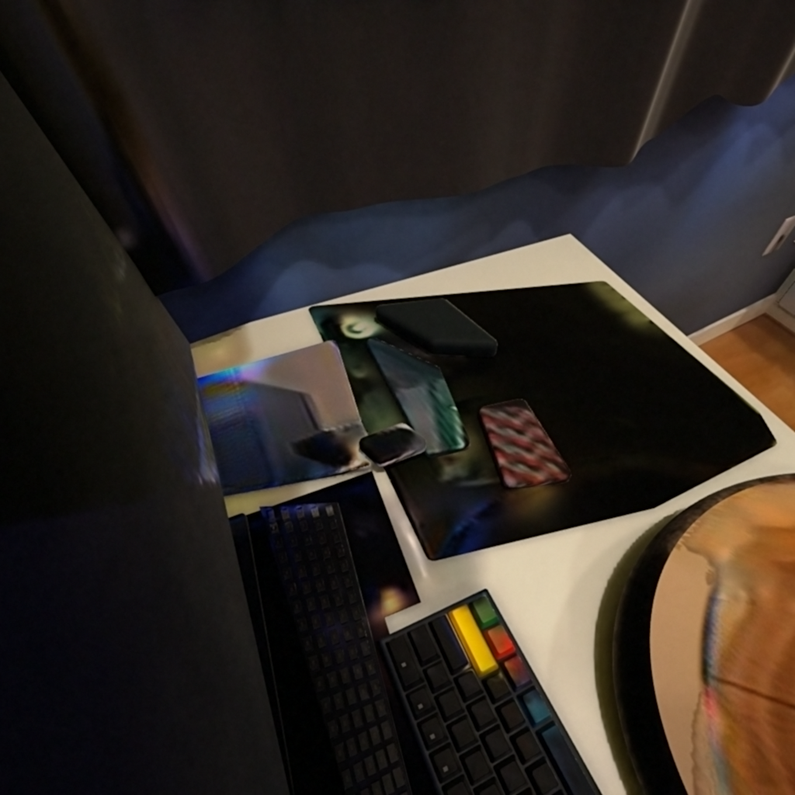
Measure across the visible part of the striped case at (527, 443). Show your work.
Physical span ≈ 6.4 cm
Edges: (493, 455), (547, 436)
Span in pixels = √((547 − 493)² + (455 − 436)²) = 57 px
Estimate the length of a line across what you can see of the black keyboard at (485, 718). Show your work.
Physical span ≈ 10.3 cm
Edges: (420, 750), (544, 690)
Span in pixels = √((544 − 420)² + (750 − 690)²) = 138 px
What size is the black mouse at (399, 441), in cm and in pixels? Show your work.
Physical span ≈ 6.2 cm
Edges: (365, 454), (419, 434)
Span in pixels = √((419 − 365)² + (454 − 434)²) = 58 px
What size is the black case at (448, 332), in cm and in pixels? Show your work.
Physical span ≈ 14.2 cm
Edges: (399, 302), (486, 356)
Span in pixels = √((486 − 399)² + (356 − 302)²) = 102 px
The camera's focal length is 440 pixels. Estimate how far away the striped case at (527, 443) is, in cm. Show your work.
Depth = focal length × physical span ÷ span in pixels = 440 × 6.4 ÷ 57 = 49.4 cm
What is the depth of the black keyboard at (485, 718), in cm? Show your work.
Depth = focal length × physical span ÷ span in pixels = 440 × 10.3 ÷ 138 = 32.8 cm
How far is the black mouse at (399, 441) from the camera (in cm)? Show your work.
Depth = focal length × physical span ÷ span in pixels = 440 × 6.2 ÷ 58 = 47.0 cm
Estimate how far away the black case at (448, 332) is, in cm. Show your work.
Depth = focal length × physical span ÷ span in pixels = 440 × 14.2 ÷ 102 = 61.3 cm
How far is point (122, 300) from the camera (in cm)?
36.7
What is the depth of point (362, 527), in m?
0.442
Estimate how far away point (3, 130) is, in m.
0.267
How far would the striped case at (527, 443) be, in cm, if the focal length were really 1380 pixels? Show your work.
Depth = focal length × physical span ÷ span in pixels = 1380 × 6.4 ÷ 57 = 154.9 cm
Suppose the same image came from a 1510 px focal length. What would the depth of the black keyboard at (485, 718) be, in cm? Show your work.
Depth = focal length × physical span ÷ span in pixels = 1510 × 10.3 ÷ 138 = 112.7 cm
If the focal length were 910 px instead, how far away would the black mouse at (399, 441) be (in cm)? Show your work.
Depth = focal length × physical span ÷ span in pixels = 910 × 6.2 ÷ 58 = 97.3 cm
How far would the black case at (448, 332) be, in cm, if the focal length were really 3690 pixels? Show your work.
Depth = focal length × physical span ÷ span in pixels = 3690 × 14.2 ÷ 102 = 513.7 cm
